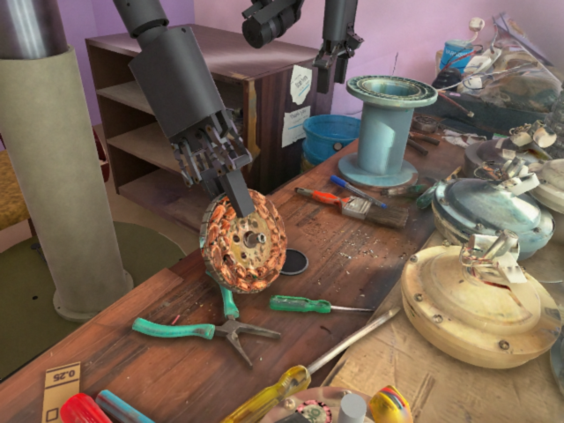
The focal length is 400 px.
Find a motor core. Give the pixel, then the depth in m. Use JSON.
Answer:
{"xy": [250, 264], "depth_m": 0.495}

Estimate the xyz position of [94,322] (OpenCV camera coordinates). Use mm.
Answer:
(-221, 131, 474)

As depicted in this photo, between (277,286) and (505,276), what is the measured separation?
272mm

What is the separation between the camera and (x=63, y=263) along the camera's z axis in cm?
88.5

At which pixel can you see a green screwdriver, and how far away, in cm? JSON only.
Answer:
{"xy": [289, 300], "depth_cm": 50.0}

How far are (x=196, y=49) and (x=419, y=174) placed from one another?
55.8 cm

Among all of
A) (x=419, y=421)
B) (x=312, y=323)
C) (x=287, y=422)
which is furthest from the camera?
(x=312, y=323)

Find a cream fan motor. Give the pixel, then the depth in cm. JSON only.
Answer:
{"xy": [480, 315], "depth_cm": 43.2}

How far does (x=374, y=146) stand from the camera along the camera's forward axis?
2.467ft

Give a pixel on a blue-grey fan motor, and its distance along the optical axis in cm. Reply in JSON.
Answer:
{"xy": [532, 225], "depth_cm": 58.2}

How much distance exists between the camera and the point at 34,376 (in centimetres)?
41.3

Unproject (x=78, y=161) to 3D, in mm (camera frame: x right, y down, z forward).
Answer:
(-397, -97, 786)

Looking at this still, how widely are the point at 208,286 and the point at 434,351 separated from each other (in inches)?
11.33

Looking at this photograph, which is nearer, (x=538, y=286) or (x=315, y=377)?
(x=315, y=377)

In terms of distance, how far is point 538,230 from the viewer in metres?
0.570

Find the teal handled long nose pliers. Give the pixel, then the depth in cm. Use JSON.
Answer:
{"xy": [230, 335], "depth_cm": 45.7}

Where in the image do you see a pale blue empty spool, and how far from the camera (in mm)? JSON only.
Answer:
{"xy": [390, 112], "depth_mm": 710}

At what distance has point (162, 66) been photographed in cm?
43.2

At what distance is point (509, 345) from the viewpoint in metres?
0.412

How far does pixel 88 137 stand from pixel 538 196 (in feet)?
2.646

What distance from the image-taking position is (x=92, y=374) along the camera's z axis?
0.419 meters

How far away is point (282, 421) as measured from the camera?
28.7cm

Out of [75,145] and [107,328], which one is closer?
[107,328]
